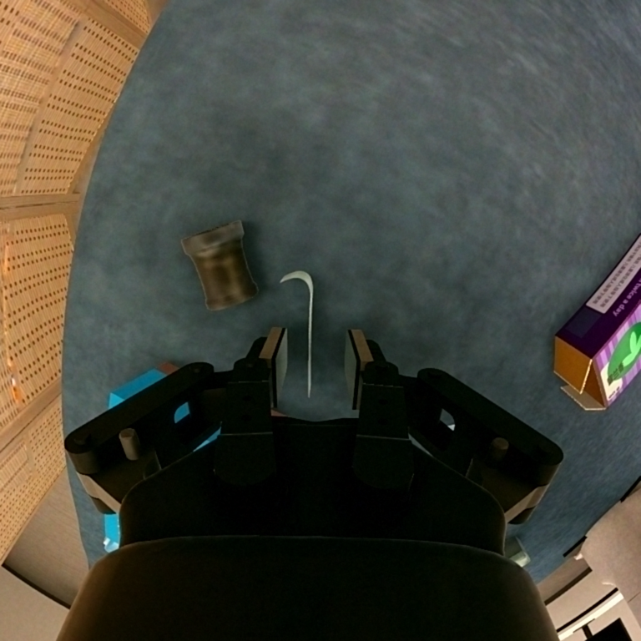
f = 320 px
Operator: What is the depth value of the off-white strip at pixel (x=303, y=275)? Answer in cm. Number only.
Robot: 15.0
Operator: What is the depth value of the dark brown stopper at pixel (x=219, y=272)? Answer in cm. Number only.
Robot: 13.3
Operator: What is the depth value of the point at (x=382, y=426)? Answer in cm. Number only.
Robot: 7.3
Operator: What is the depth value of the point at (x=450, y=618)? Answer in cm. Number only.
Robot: 1.7
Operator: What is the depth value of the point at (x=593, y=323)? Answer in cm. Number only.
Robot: 15.3
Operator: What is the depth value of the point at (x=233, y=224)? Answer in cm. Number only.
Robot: 13.0
